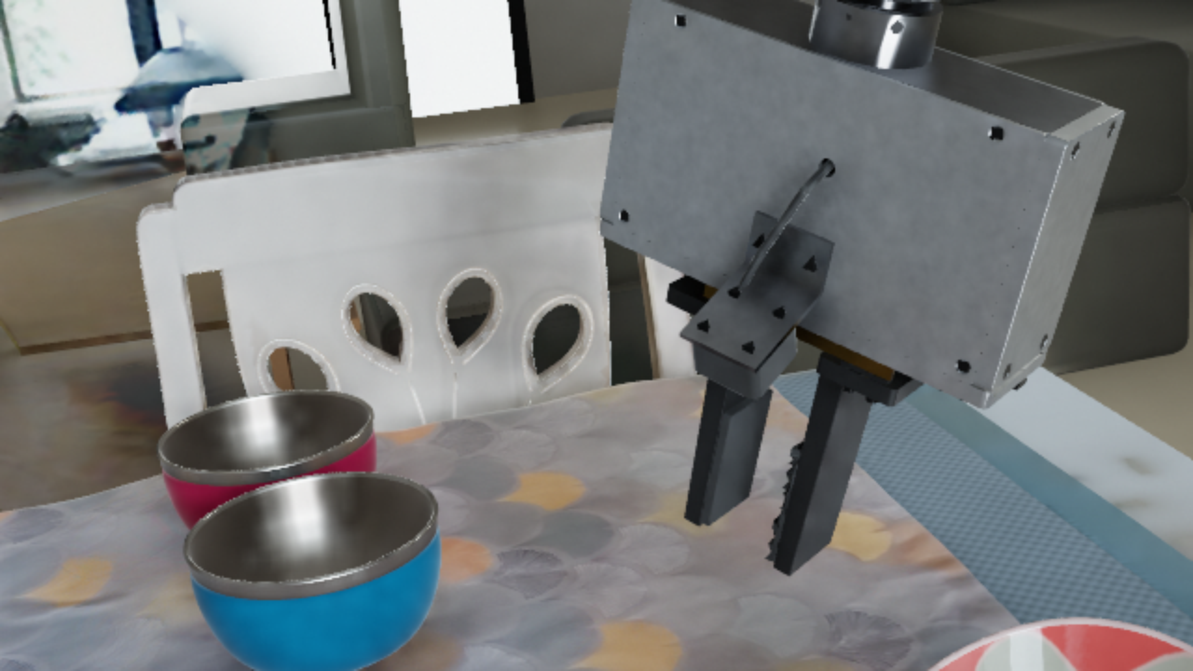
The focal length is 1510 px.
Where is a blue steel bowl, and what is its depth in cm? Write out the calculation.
Location: (308, 601)
Endpoints: (190, 571), (439, 571)
Span in the image = 439 - 190 = 249 px
True span ~ 11.5 cm
Distance = focal length * true span / span in the image = 1510 * 11.5 / 249 = 69.7 cm
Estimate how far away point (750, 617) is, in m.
0.739
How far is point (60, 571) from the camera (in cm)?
86.7
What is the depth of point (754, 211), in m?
0.459
